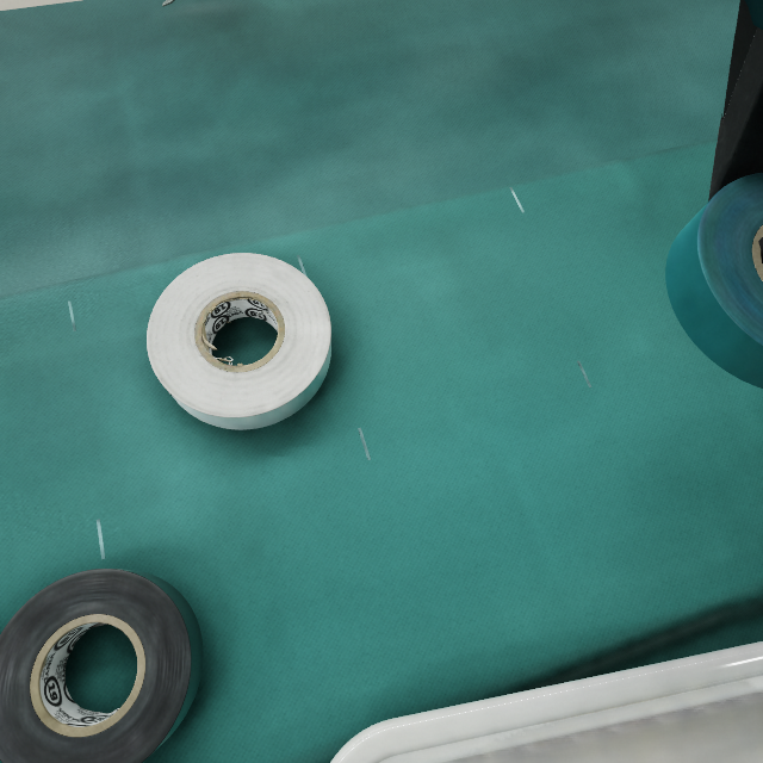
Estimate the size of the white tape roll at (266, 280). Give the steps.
True span ≈ 7.8 cm
Opposite edges: (178, 276), (306, 403)
Span in the image = √((306 - 178)² + (403 - 276)²) = 180 px
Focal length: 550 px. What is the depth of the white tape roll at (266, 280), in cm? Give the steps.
Depth = focal length · true span / span in the image = 550 · 7.8 / 180 = 23.8 cm
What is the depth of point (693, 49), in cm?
37.1
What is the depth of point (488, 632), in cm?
21.9
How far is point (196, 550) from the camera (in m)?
0.221
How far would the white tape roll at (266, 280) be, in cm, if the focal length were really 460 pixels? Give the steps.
Depth = focal length · true span / span in the image = 460 · 7.8 / 180 = 19.9 cm
